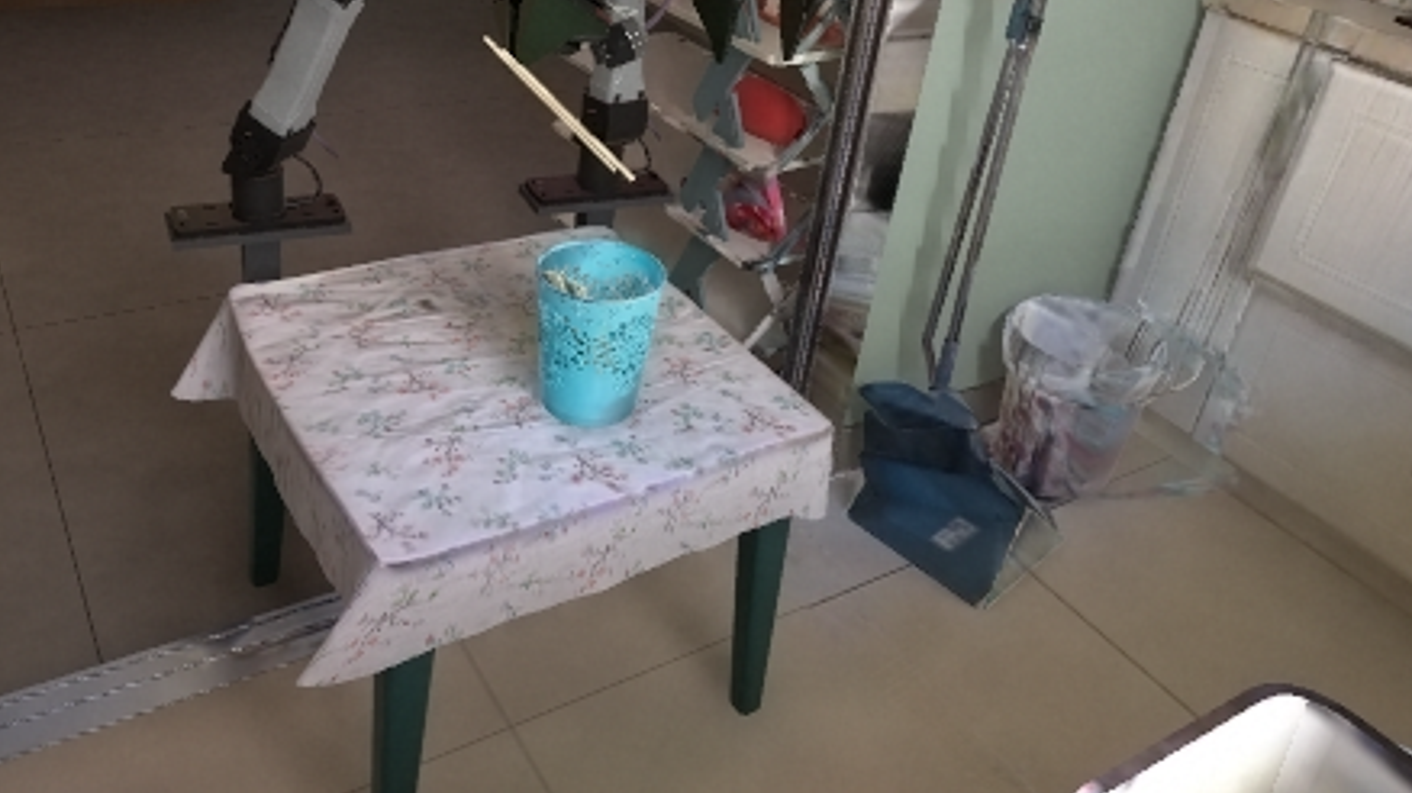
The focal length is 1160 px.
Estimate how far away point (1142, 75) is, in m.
1.812
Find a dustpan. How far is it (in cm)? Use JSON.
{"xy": [939, 549], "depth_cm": 170.8}
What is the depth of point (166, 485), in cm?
163.4
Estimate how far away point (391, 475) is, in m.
1.065
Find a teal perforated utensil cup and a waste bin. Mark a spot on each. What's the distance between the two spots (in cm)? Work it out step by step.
Teal perforated utensil cup: at (562, 394), depth ≈ 115.9 cm
Waste bin: at (1068, 430), depth ≈ 179.6 cm
Difference in the image plane ≈ 73.6 cm
Depth difference = 179.6 - 115.9 = 63.7 cm
Total distance = √(difference in the image plane² + depth difference²) = √(73.6² + 63.7²) = 97.3 cm
